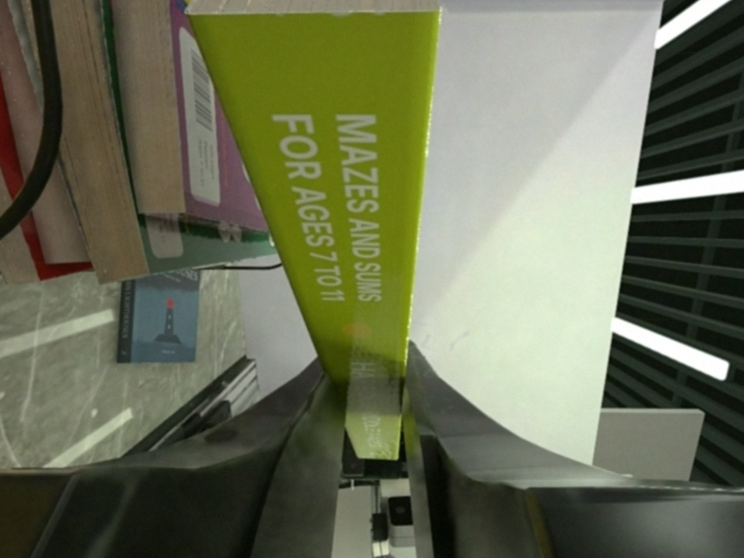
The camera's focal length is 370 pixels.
The off-center distance of pixel column 134, row 89 from the gripper centerline is 8.7 cm left.
Moving straight along its axis, the tool tip reaches the level of pixel column 134, row 89 after 7.6 cm.
